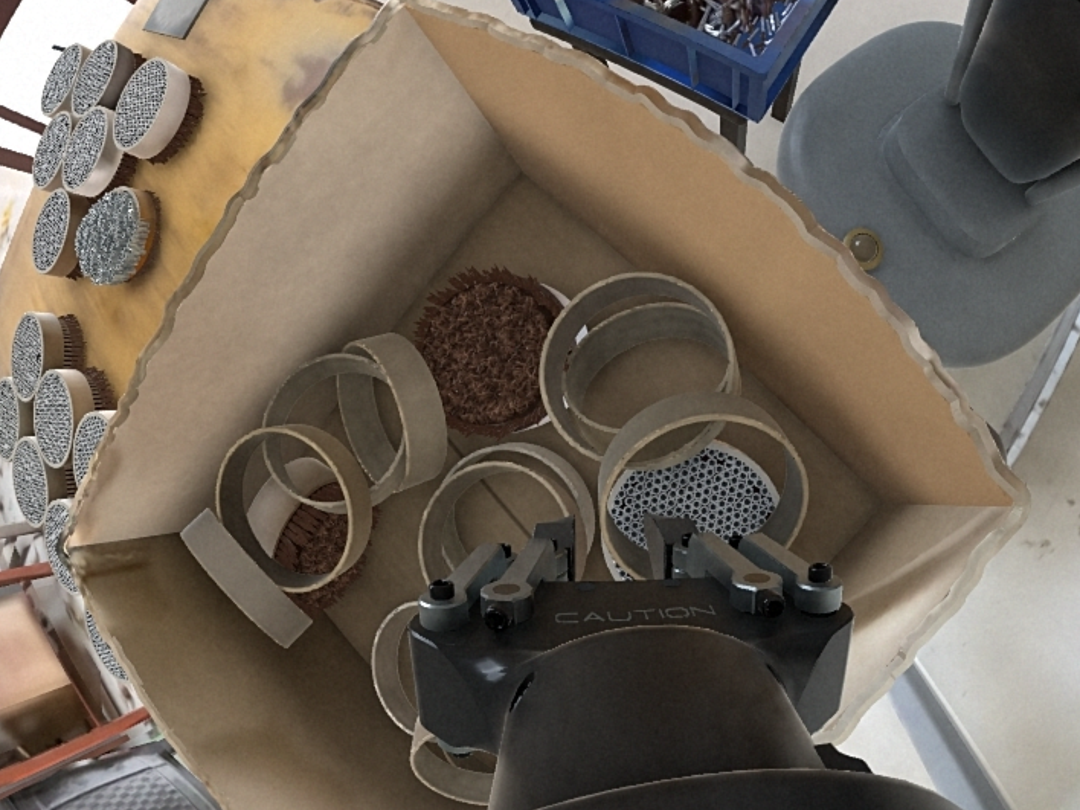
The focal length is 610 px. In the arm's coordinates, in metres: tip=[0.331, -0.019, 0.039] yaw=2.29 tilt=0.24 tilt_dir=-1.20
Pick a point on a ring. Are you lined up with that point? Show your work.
Ring: at (636, 437)
Where the gripper would land: (633, 494)
Error right in the picture ≈ 0.010 m
Error up in the picture ≈ 0.033 m
Picture right, in the arm's axes = (cos(yaw), sin(yaw)) = (cos(2.29), sin(2.29)) = (-0.659, 0.752)
Picture up, in the arm's axes = (-sin(yaw), cos(yaw)) = (-0.752, -0.659)
Move = error right * picture right + error up * picture up = 0.010 * (-0.659, 0.752) + 0.033 * (-0.752, -0.659) = (-0.031, -0.014) m
Target = tip + move = (0.331, -0.019) + (-0.031, -0.014) = (0.300, -0.033) m
Length of the move = sqrt((-0.031)^2 + (-0.014)^2) = 0.034 m
Lined up (within 0.02 m)? 0.034 >= 0.02, so no
